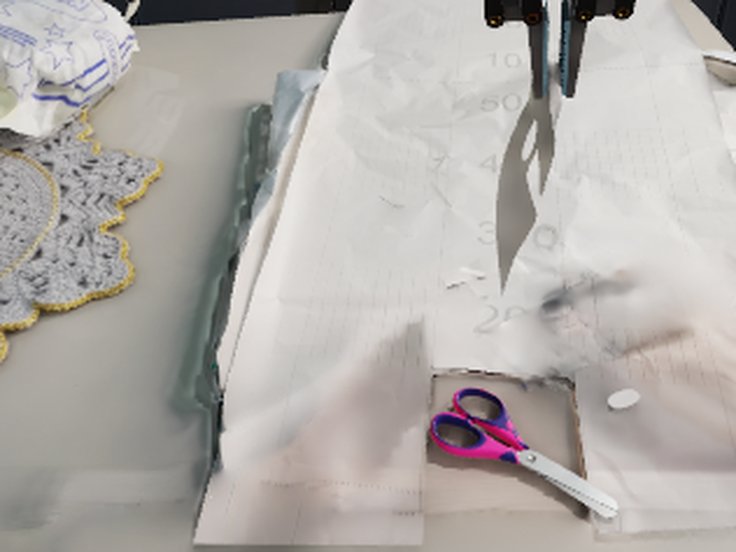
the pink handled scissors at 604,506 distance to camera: 530 mm
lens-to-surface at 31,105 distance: 844 mm
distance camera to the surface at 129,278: 710 mm
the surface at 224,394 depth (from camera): 602 mm
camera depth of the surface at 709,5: 2083 mm
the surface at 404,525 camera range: 533 mm
